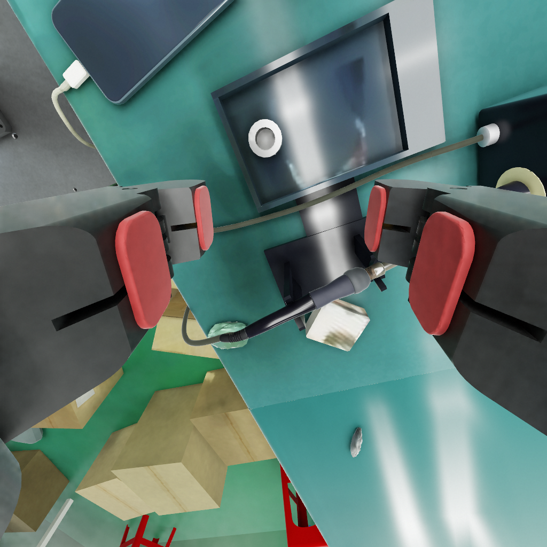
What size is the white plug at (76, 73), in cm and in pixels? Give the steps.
Real span ≈ 2.0 cm
Edges: (67, 82), (83, 67)
Span in the image = √((83 − 67)² + (82 − 67)²) = 22 px
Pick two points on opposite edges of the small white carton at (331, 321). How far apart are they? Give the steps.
Real span ≈ 6.3 cm
Edges: (310, 314), (361, 332)
Span in the image = √((361 − 310)² + (332 − 314)²) = 54 px
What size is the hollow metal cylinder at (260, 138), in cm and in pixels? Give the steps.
Real span ≈ 2.9 cm
Edges: (248, 138), (281, 138)
Span in the image = 281 − 248 = 33 px
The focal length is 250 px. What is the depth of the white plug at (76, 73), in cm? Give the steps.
Depth = focal length × real span ÷ span in the image = 250 × 2.0 ÷ 22 = 22.7 cm
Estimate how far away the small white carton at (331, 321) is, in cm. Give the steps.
Depth = focal length × real span ÷ span in the image = 250 × 6.3 ÷ 54 = 29.2 cm
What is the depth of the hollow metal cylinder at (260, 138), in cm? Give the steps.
Depth = focal length × real span ÷ span in the image = 250 × 2.9 ÷ 33 = 22.0 cm
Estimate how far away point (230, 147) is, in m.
0.240
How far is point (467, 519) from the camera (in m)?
0.509
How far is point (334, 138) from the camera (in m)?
0.228
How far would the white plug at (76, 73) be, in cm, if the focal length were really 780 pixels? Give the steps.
Depth = focal length × real span ÷ span in the image = 780 × 2.0 ÷ 22 = 70.9 cm
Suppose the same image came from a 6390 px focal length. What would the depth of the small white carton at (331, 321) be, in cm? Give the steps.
Depth = focal length × real span ÷ span in the image = 6390 × 6.3 ÷ 54 = 745.5 cm
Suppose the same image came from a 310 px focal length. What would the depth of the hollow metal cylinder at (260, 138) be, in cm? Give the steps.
Depth = focal length × real span ÷ span in the image = 310 × 2.9 ÷ 33 = 27.2 cm
